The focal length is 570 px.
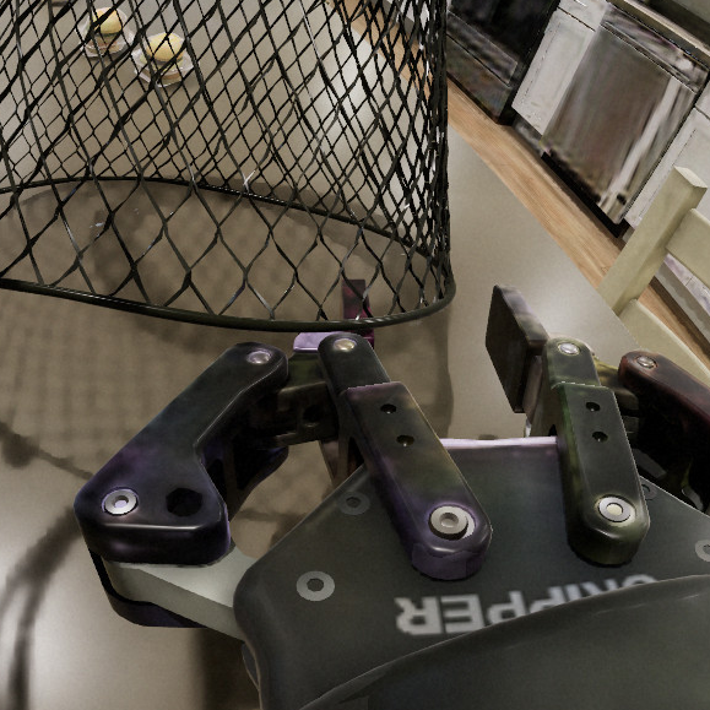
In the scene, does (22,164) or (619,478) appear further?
(22,164)

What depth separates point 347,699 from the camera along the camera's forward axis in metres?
0.05

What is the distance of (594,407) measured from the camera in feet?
0.33

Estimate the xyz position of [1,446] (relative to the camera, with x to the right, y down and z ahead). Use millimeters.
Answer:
(-113, 32, 159)

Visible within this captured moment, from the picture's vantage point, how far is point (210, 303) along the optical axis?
22.4 cm

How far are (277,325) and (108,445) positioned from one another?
0.293 ft

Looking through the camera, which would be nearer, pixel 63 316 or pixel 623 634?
pixel 623 634

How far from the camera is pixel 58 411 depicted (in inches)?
6.83

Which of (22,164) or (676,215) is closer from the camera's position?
(22,164)

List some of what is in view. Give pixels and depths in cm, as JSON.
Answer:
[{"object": "wooden chair", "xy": [684, 236], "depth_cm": 41.8}]

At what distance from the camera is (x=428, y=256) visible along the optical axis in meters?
0.16

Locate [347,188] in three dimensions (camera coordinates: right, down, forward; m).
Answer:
(-0.004, -0.092, 0.306)

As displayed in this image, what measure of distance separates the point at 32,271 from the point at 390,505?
0.19 m

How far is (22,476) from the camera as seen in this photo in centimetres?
15.6

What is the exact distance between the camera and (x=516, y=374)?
0.14 metres

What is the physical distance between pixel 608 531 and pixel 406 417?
3.8 cm

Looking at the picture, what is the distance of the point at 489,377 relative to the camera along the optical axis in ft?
0.80

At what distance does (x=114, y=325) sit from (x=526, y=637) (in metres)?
0.19
